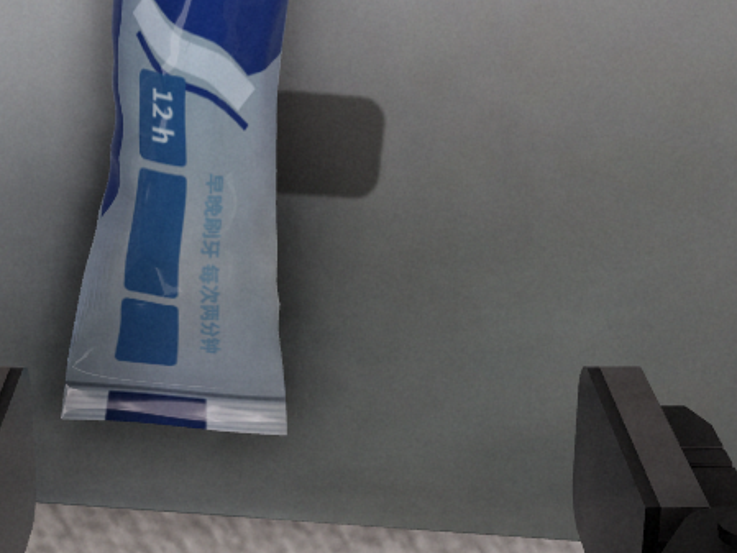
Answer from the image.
Depth to pixel (184, 40), please. Give it in mm.
approximately 334 mm
Which has more distance from the camera: pixel (668, 238) or pixel (161, 135)?
pixel (668, 238)
What distance is pixel (210, 353) from the camera at? Give it in mm.
approximately 378 mm
Depth to pixel (391, 269), please. Give it in mm.
approximately 394 mm
How far is pixel (28, 155) to pixel (668, 238)? Give it in mm.
approximately 154 mm
What distance separates pixel (570, 210) from the camera? Give it in mm.
approximately 392 mm
Let me know the depth of pixel (28, 155). Give it in mm.
approximately 376 mm
